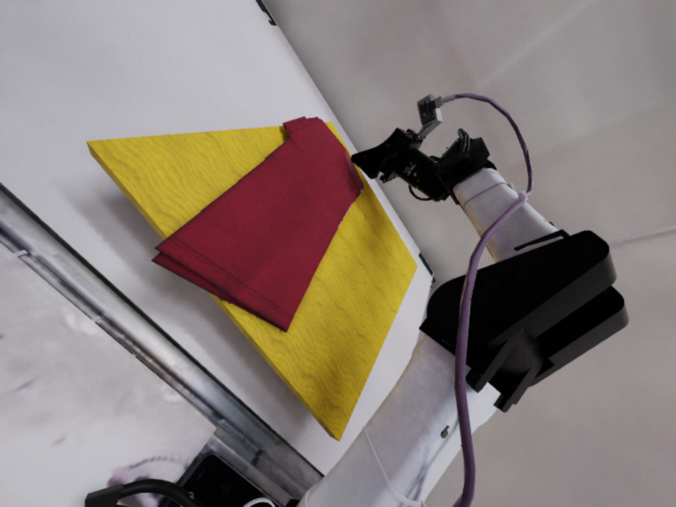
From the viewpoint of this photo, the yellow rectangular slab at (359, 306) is 364 mm away.
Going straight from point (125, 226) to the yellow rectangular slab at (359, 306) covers 354 mm.
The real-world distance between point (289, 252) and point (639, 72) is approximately 744 mm.
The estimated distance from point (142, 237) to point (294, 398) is 324 mm.
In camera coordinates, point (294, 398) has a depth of 327 mm.
